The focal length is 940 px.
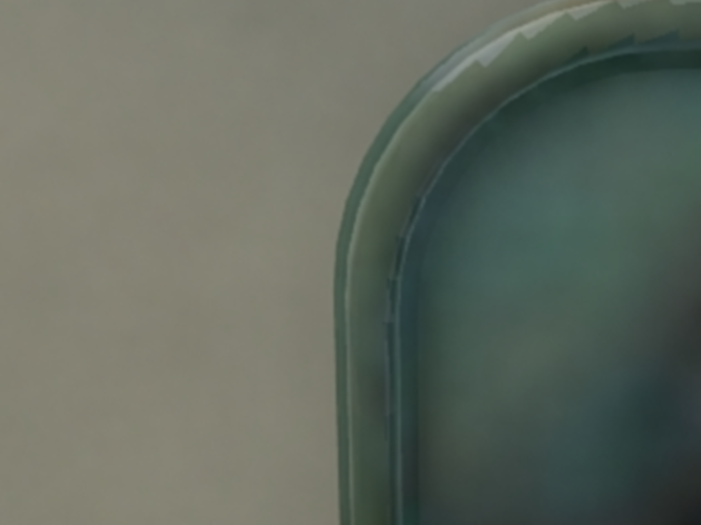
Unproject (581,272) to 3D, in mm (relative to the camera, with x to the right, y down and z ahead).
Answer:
(23, 1, 90)

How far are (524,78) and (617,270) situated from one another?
22 mm

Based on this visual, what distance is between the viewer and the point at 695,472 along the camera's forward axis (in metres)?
0.093

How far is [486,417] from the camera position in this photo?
93 mm

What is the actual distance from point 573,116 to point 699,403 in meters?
0.032

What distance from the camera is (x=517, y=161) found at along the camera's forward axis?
0.288ft

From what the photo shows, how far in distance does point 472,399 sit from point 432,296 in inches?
0.44

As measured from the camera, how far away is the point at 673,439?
9.3 cm

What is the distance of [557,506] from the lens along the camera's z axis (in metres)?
0.094

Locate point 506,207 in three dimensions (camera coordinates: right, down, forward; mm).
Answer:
(15, -5, 89)

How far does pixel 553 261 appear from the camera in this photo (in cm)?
9.0

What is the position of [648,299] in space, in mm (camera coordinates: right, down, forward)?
(29, 4, 90)

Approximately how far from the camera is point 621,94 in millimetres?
87

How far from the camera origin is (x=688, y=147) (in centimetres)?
8.8

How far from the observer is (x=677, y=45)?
8.3 centimetres

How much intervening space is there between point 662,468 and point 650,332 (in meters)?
0.014
